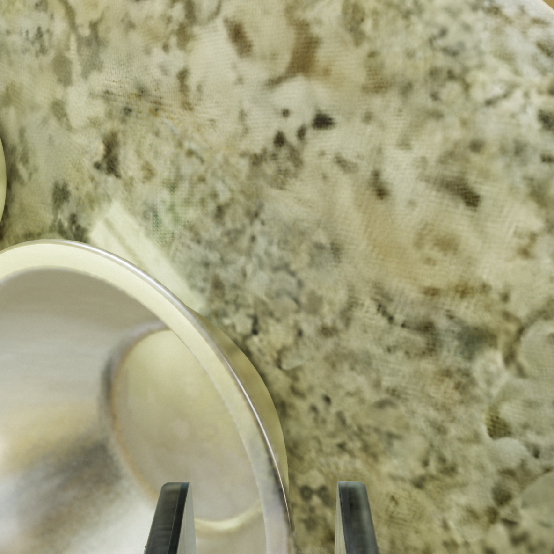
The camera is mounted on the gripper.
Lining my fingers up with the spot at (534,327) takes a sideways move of 6.5 centimeters right.
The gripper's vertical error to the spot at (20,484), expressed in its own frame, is 4.0 centimeters down.
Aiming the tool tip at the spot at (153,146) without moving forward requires 3.7 centimeters left and 7.5 centimeters up.
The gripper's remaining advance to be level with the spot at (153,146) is 8.7 centimeters.
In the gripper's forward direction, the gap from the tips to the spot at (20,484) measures 7.7 centimeters.
